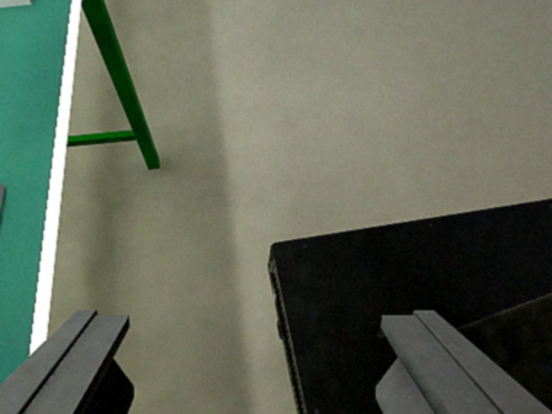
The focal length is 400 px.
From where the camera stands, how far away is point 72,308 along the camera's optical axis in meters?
1.067

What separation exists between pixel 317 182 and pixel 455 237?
1.884ft

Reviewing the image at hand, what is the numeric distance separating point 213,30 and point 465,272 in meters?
1.306

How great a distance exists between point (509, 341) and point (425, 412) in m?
0.425

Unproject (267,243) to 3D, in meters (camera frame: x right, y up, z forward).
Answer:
(-0.029, -0.106, 1.195)

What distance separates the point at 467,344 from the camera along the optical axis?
82 mm

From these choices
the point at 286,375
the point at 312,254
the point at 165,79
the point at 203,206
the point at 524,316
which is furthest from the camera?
the point at 165,79

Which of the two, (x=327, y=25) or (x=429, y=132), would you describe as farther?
(x=327, y=25)

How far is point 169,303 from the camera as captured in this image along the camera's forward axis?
3.590ft

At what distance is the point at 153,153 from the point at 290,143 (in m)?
0.452

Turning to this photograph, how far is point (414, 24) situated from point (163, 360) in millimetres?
1543

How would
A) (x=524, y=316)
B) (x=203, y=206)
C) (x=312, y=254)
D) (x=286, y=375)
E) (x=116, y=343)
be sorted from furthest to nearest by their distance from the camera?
1. (x=203, y=206)
2. (x=286, y=375)
3. (x=312, y=254)
4. (x=524, y=316)
5. (x=116, y=343)

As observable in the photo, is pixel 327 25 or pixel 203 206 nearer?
pixel 203 206

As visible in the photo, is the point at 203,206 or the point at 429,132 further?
the point at 429,132

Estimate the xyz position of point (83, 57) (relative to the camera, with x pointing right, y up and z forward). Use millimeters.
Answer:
(-741, 573, 1474)

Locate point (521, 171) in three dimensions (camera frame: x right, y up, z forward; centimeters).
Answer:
(78.3, 11.5, 136.9)

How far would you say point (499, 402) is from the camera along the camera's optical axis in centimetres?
6.6

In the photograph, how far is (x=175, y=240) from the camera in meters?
1.176

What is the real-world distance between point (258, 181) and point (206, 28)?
2.389 feet

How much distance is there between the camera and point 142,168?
4.191 ft

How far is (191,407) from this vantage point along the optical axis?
3.241 ft

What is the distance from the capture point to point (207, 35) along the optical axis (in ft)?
5.129

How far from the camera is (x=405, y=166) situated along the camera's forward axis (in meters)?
1.348
